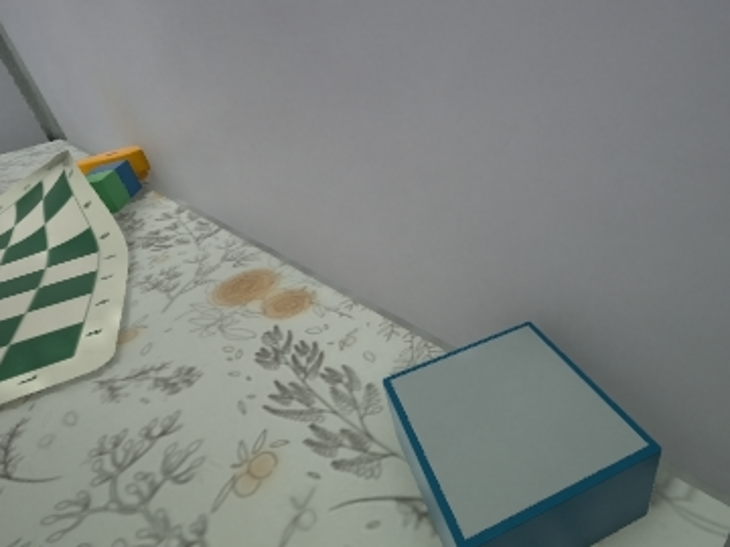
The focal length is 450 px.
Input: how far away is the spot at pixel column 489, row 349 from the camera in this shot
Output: Approx. 0.150 m.
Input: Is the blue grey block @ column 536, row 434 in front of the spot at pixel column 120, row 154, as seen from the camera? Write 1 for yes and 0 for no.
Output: 1
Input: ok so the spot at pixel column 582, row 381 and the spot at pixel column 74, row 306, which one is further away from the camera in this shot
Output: The spot at pixel column 74, row 306.
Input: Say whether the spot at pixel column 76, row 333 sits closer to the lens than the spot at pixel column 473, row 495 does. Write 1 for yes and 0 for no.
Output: 0
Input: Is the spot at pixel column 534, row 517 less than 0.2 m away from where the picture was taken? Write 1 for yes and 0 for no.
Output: 1
